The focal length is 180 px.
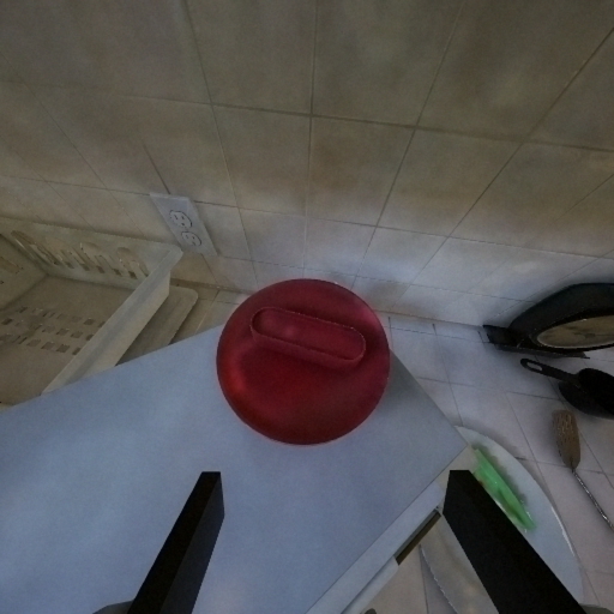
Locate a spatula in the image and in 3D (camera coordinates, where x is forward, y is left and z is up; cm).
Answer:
(564, 444), at (30.5, -43.9, -23.4)

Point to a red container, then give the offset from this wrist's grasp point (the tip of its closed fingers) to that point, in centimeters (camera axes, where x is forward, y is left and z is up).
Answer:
(323, 373), offset (3.4, 0.0, 2.5)

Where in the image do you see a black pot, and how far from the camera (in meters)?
[583, 396], 0.333 meters

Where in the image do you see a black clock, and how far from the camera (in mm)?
(542, 333), 352 mm

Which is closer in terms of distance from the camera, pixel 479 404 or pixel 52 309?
pixel 479 404

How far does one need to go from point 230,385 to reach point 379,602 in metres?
0.359

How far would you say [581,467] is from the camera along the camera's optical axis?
0.305 meters

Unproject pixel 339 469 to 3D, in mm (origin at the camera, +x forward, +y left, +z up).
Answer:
(133, -25, -121)

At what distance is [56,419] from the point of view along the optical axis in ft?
0.459

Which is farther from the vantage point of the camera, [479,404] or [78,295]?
[78,295]

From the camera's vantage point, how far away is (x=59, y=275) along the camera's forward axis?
1.442ft

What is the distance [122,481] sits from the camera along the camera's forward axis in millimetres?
123

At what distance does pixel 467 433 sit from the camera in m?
0.303

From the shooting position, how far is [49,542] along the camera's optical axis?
10.7 centimetres

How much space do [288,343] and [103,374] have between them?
0.181 meters

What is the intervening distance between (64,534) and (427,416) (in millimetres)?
261

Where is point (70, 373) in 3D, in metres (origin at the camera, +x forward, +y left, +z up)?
(0.217, 0.288, -0.081)

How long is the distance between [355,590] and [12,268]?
83.3cm

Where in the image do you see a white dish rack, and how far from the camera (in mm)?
(18,368), 323 mm

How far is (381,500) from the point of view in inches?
4.94

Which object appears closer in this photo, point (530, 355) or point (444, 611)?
point (444, 611)

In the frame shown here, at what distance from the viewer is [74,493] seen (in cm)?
11.9
